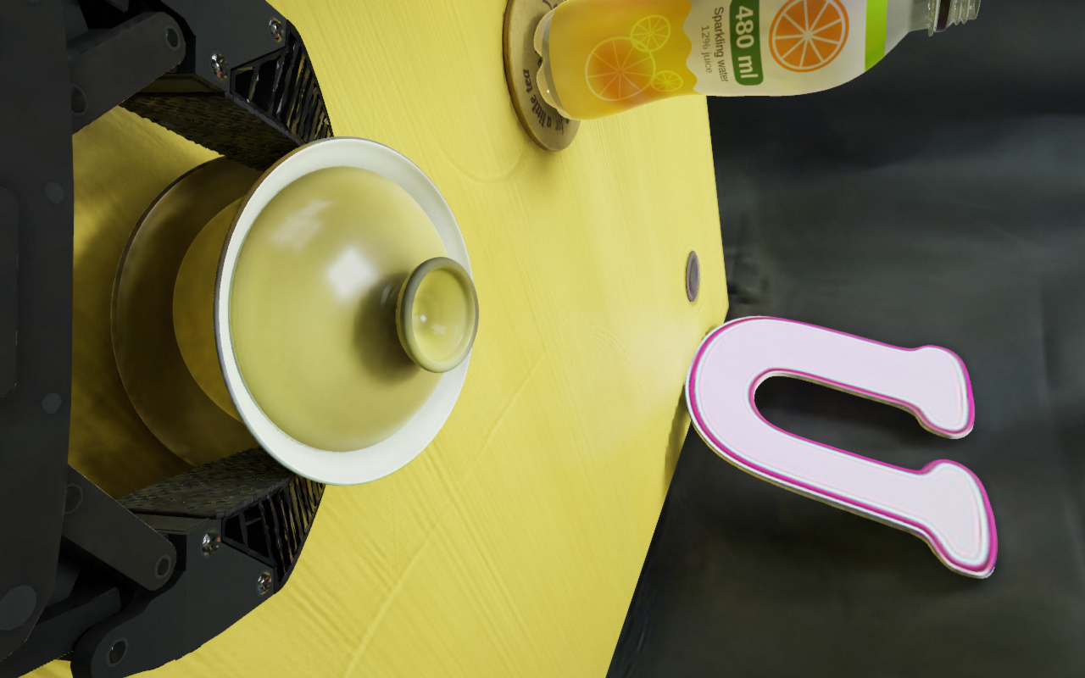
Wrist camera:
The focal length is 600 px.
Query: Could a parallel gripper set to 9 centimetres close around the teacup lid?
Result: Yes.
